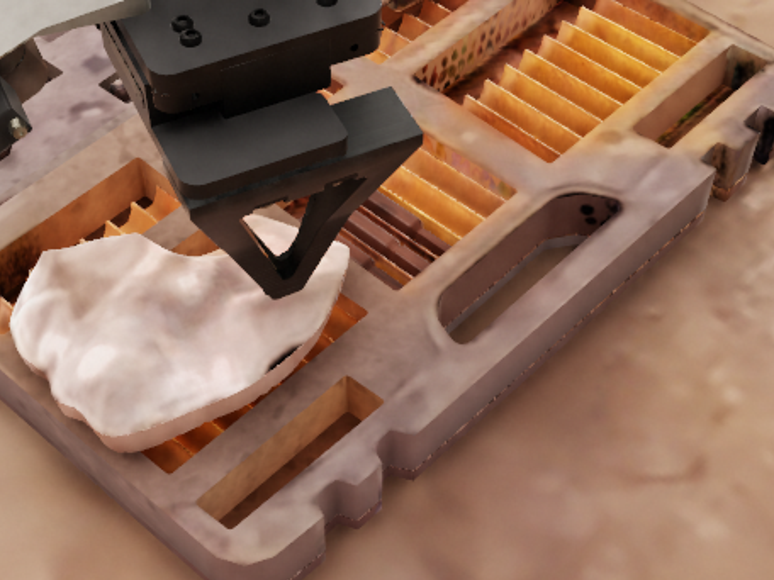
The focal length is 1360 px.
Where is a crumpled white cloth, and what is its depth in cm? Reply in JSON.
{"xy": [141, 379], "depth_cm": 45.5}
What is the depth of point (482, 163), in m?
0.544
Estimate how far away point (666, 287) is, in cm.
54.2
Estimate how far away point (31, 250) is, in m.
0.534
